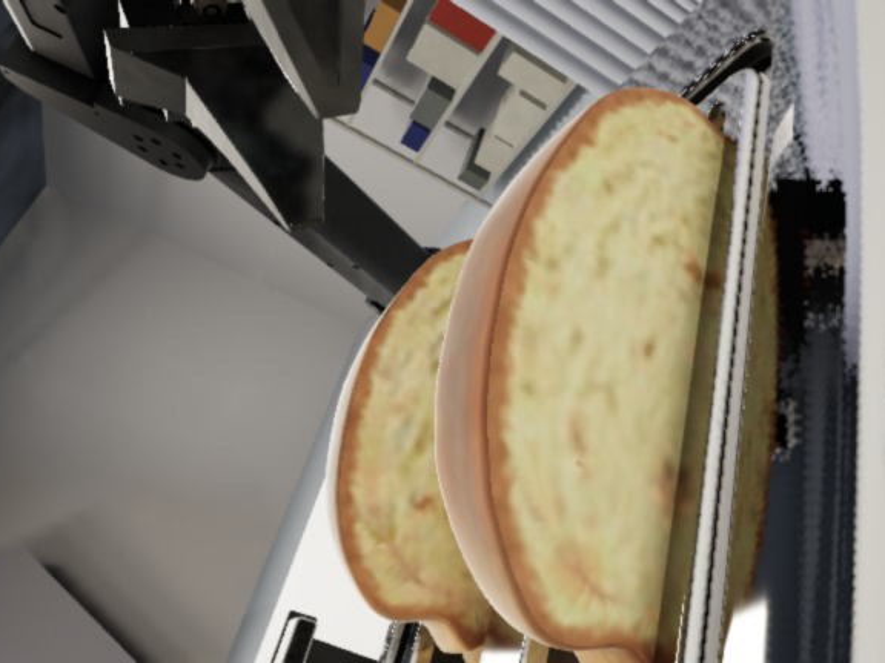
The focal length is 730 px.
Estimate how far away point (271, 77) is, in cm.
21.5
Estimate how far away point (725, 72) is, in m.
0.158
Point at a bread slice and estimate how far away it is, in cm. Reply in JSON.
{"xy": [584, 243], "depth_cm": 11.2}
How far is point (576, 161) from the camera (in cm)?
11.6
